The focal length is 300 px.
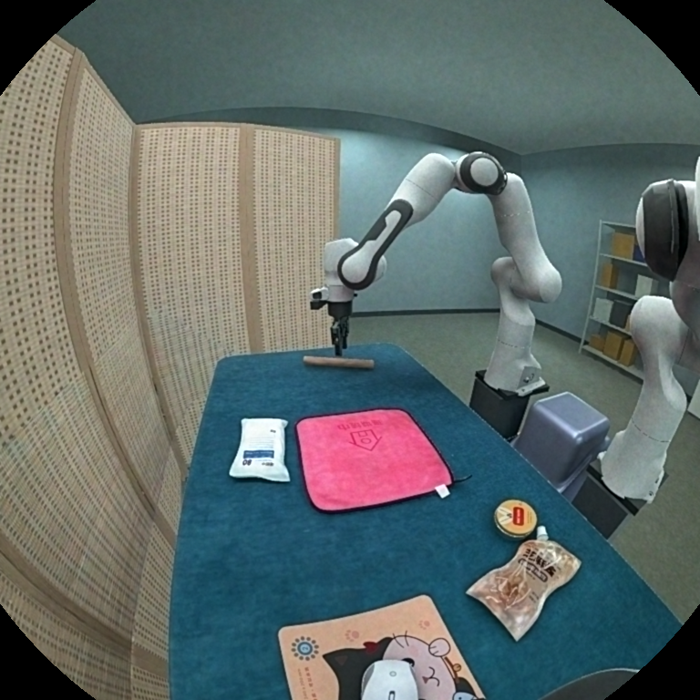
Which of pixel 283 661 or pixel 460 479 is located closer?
pixel 283 661

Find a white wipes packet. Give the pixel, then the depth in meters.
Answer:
(257,451), 0.538 meters

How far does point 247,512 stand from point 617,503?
2.377ft

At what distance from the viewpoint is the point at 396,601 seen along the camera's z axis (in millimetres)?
295

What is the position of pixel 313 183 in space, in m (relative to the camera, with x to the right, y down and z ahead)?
(-0.182, -0.822, 1.308)

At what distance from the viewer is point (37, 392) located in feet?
1.133

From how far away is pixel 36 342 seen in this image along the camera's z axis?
0.351 metres

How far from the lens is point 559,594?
0.251 m

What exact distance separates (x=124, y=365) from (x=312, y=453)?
71.7cm

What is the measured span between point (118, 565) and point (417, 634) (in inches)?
29.33

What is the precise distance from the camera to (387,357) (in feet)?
3.497

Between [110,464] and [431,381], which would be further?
[431,381]

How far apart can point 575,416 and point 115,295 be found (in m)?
1.424

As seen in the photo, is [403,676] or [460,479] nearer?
[403,676]

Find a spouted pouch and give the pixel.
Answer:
(541,571)

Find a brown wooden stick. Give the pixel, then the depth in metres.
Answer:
(366, 364), 0.968 metres

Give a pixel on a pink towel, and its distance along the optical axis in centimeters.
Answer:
(332, 447), 60.0 centimeters

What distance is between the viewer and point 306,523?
16.62 inches

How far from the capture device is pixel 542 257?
64.1 cm

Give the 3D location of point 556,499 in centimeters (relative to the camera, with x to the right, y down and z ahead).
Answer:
(39.8, 28.9, 42.6)

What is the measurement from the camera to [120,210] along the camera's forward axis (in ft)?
2.480
